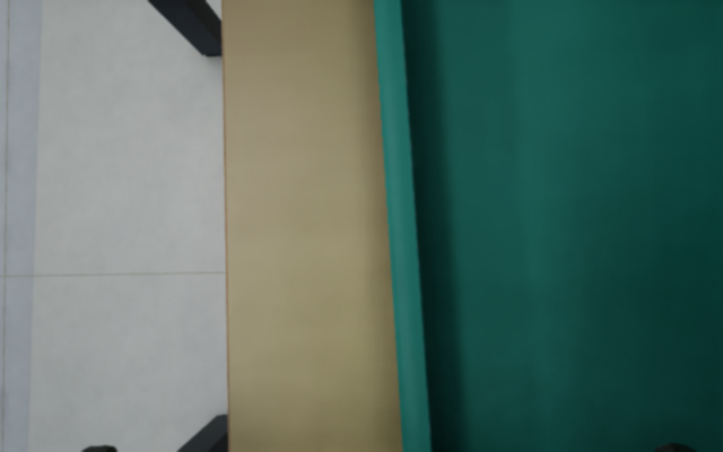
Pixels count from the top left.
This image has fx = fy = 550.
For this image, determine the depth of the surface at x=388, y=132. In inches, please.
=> 4.0 inches
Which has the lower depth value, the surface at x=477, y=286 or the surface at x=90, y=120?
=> the surface at x=477, y=286
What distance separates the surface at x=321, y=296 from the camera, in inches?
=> 5.0 inches
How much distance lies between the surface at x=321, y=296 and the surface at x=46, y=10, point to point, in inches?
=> 40.5 inches
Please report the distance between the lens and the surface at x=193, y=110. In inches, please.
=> 35.4 inches
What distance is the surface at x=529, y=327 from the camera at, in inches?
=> 4.7 inches
